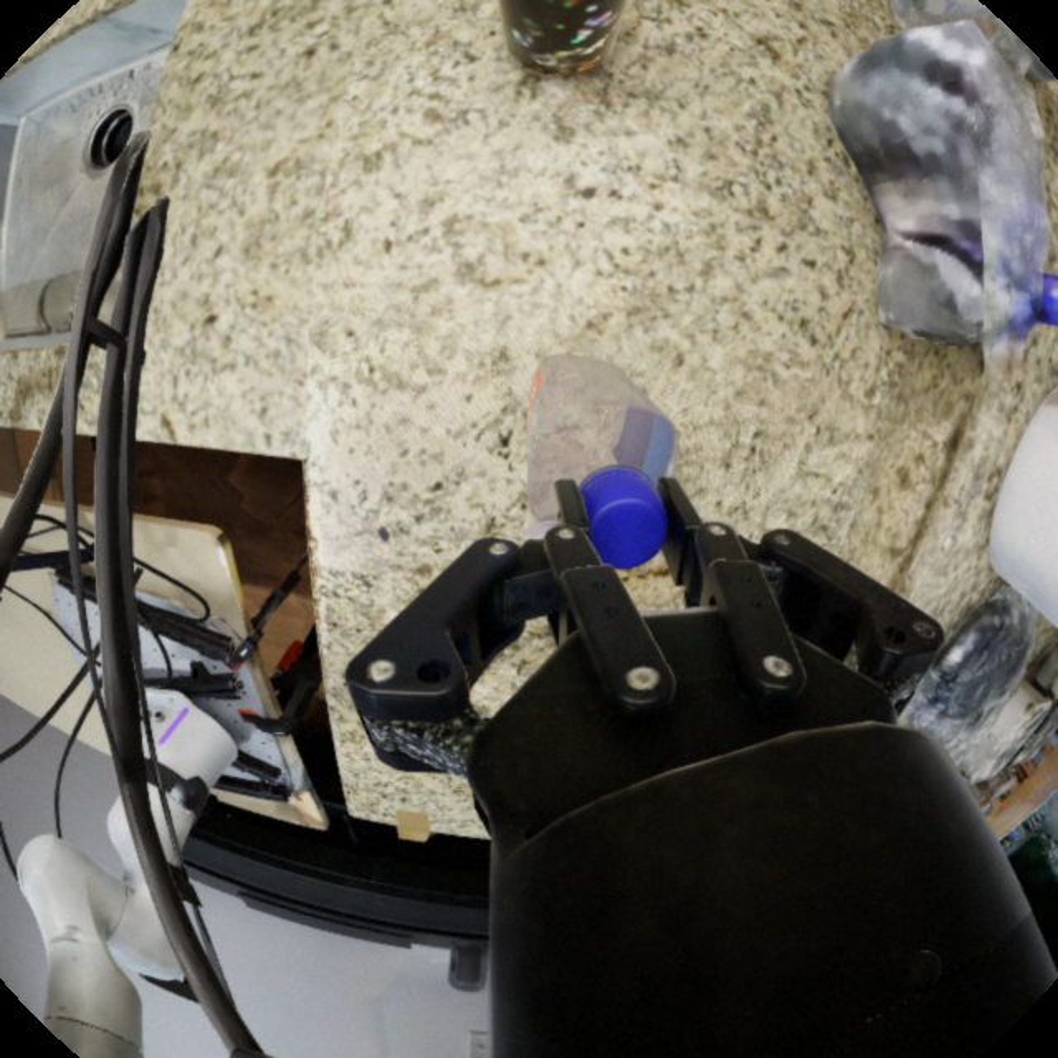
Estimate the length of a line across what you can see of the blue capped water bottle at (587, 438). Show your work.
Physical size ≈ 6.5 cm
Endpoints: (527, 438), (679, 438)
Apparent size = 679 - 527 = 152 px
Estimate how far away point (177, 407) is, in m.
0.324
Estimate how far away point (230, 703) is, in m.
0.588
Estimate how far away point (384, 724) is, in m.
0.083
